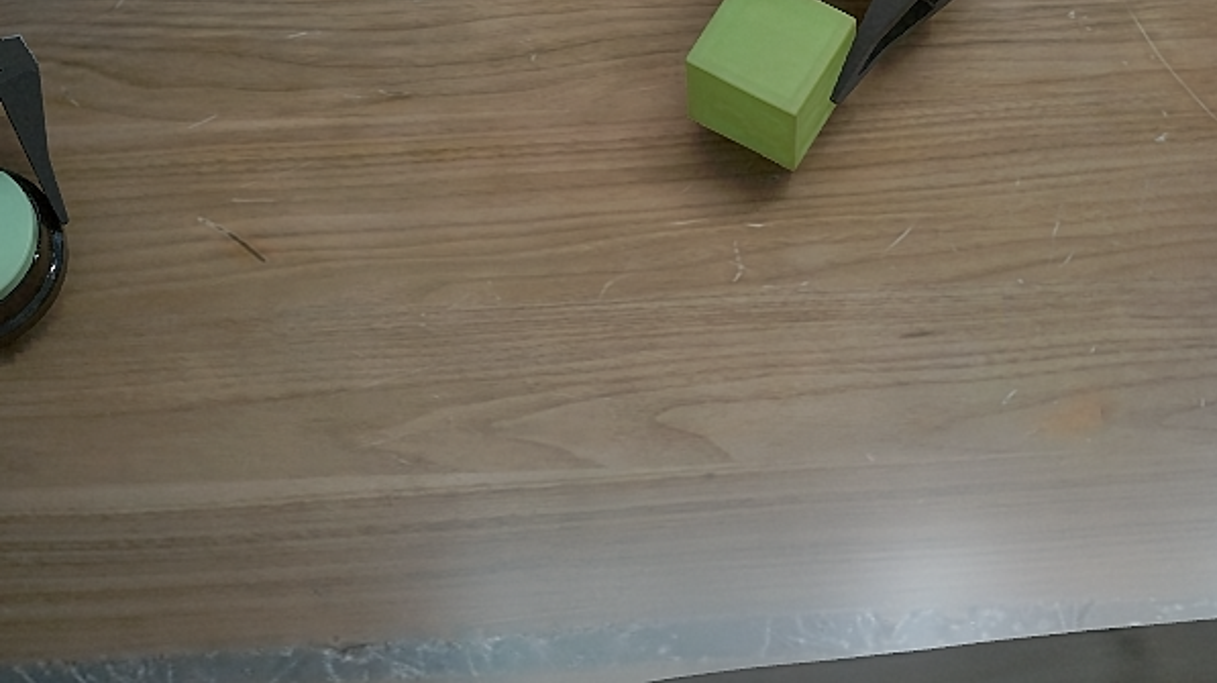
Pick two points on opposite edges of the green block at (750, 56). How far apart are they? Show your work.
Real span ~ 6.4 cm
Opposite edges: (702, 32), (829, 97)
Apparent span = sqrt((829 - 702)**2 + (97 - 32)**2) = 143 px
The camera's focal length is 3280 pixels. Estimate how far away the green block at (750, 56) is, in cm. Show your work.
Distance = focal length * real span / apparent span = 3280 * 6.4 / 143 = 146.8 cm
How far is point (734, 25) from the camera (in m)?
1.417
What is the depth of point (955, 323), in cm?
143.5
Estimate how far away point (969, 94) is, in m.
1.484
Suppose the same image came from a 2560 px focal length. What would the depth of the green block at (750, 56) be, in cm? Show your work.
Distance = focal length * real span / apparent span = 2560 * 6.4 / 143 = 114.6 cm
